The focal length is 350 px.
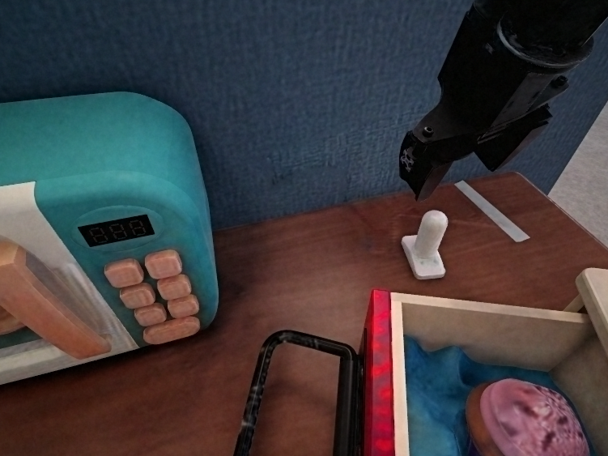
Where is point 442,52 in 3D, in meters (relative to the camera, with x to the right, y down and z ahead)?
(0.112, -0.142, 0.286)

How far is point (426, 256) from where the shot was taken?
301 millimetres

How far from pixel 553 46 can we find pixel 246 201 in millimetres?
252

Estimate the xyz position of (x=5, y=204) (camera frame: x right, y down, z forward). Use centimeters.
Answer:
(-12.9, -1.0, 15.2)

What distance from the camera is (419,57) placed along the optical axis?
28.4 cm

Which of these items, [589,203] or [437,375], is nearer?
[437,375]

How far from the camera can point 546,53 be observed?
149mm

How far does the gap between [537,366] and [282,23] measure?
0.274 m

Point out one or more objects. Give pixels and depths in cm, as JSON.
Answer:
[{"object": "white peg", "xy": [430, 228], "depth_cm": 27.9}]

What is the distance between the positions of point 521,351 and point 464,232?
0.152 meters

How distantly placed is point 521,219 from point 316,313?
0.231 m

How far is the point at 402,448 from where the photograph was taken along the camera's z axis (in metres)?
0.141

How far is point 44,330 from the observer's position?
0.189m

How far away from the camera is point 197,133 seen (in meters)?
0.276

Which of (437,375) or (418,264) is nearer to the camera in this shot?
(437,375)

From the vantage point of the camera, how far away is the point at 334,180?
0.350m

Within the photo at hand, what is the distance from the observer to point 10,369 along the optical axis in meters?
0.227
